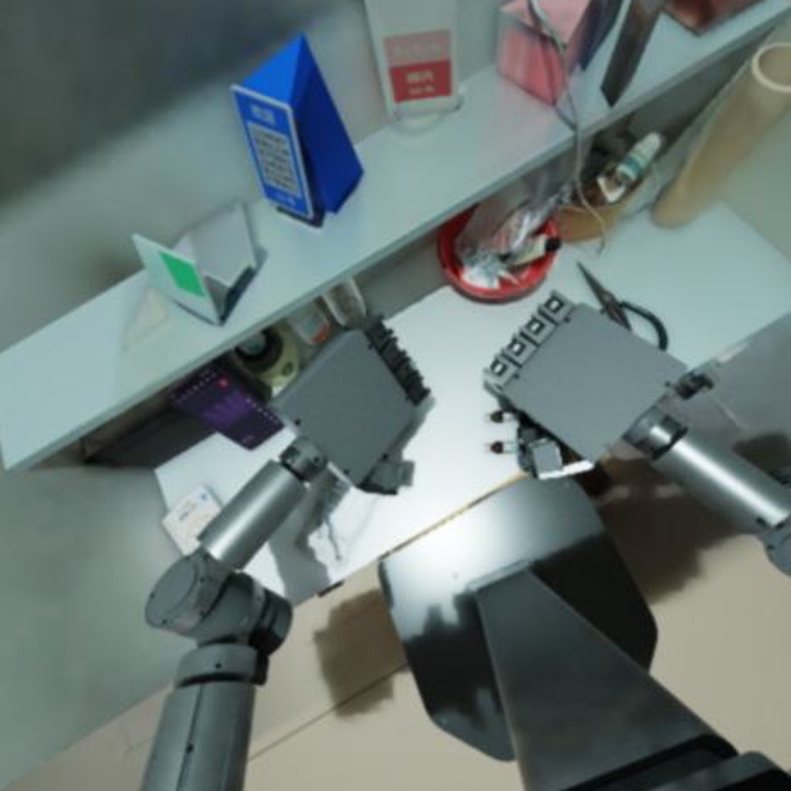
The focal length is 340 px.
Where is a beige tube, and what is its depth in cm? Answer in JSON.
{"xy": [754, 88], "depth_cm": 37.8}
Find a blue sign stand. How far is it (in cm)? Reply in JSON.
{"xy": [288, 112], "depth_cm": 28.6}
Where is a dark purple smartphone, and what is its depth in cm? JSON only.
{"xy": [194, 398], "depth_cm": 43.9}
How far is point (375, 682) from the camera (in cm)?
118.0
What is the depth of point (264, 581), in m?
0.505
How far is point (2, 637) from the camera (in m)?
0.298
